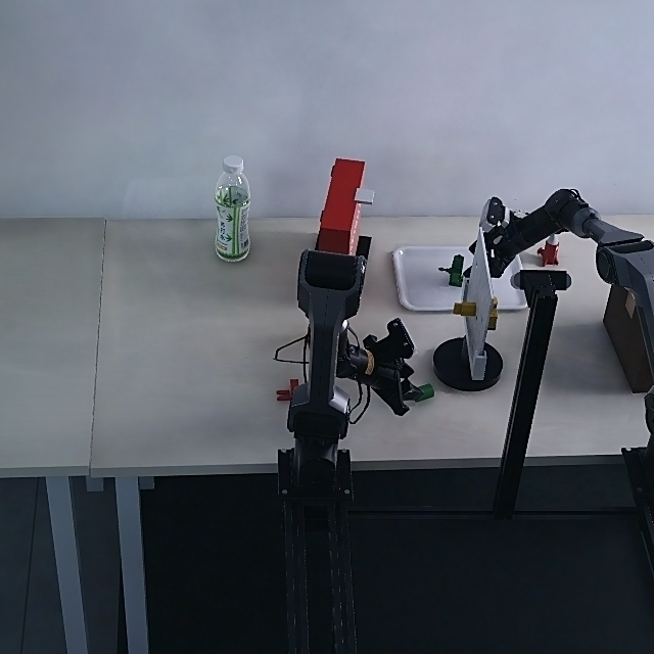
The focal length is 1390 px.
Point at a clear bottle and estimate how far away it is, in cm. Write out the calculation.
Location: (226, 199)
Edge pixels: (217, 215), (248, 215)
Size in the image = 248 - 217 = 31 px
True size ~ 6.0 cm
Depth = focal length * true size / size in the image = 1390 * 6.0 / 31 = 269.0 cm
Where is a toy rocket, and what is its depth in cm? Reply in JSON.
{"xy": [552, 258], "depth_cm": 283.3}
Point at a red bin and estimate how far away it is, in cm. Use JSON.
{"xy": [341, 219], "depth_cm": 260.5}
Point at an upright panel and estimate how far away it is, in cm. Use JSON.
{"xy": [480, 285], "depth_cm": 246.4}
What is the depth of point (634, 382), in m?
2.558
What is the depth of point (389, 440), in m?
2.447
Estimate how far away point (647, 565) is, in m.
2.277
